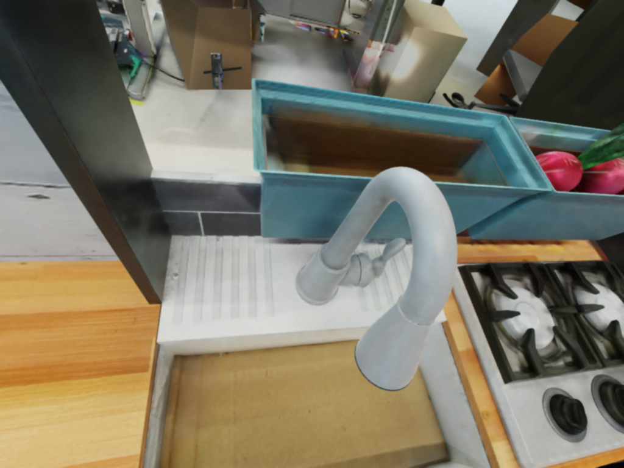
Query: What is the distance between the camera and the tap lever at pixel (373, 269)?
Result: 29.7cm
Query: Of the two, point (187, 70) and point (552, 457), which is closest to the camera?
Result: point (552, 457)
Query: What's the camera's distance to point (58, 19)?
Result: 11.8cm
Query: Where along the depth axis is the stove knob at pixel (573, 409), counting from the camera?
Result: 29.8cm
